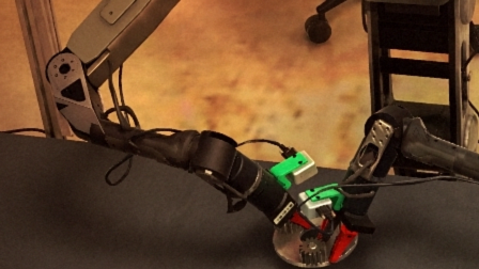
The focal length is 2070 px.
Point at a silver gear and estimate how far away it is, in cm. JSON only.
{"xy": [311, 253], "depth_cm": 326.7}
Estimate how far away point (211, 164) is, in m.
3.162
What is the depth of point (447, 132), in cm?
377.0
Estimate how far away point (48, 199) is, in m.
3.535
